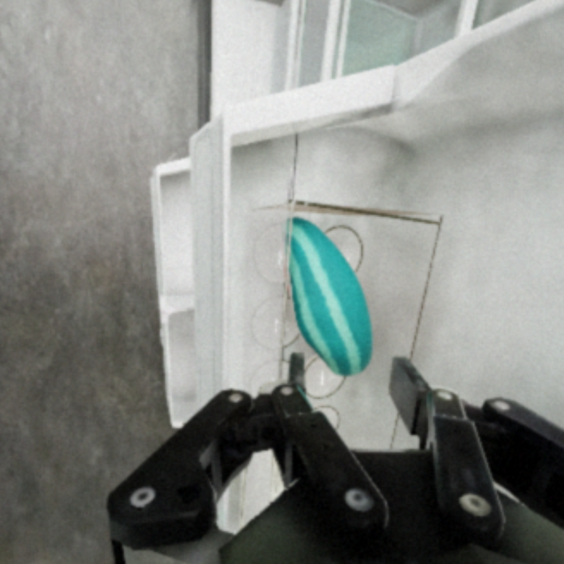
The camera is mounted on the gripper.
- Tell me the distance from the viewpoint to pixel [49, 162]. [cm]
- 121.1 cm
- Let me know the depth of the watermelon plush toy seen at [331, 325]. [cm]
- 20.5 cm
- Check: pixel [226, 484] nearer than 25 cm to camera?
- yes
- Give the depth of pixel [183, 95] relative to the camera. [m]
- 1.315 m
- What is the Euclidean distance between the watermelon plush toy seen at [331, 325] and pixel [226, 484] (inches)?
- 4.7 in
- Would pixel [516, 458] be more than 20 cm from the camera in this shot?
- no
